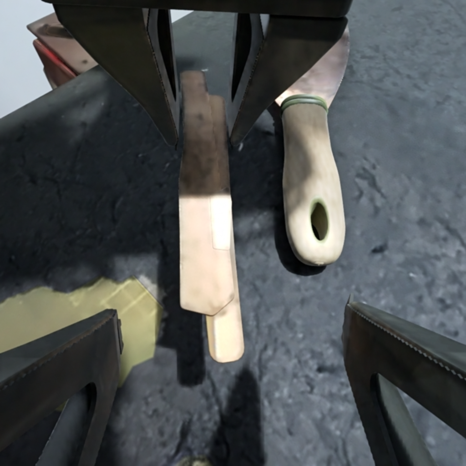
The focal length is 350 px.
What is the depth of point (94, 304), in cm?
16.4
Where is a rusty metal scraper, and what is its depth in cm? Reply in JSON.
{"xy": [305, 107], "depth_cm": 19.7}
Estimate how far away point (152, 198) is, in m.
0.191
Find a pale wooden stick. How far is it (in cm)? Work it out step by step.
Pixel: (202, 225)
Edges: (179, 218), (231, 214)
Span in pixels = sqrt((231 - 179)^2 + (218 - 214)^2) = 52 px
Real span ≈ 1.9 cm
Distance from the camera = focal length * real span / span in pixels = 350 * 1.9 / 52 = 12.8 cm
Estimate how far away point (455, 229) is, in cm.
18.3
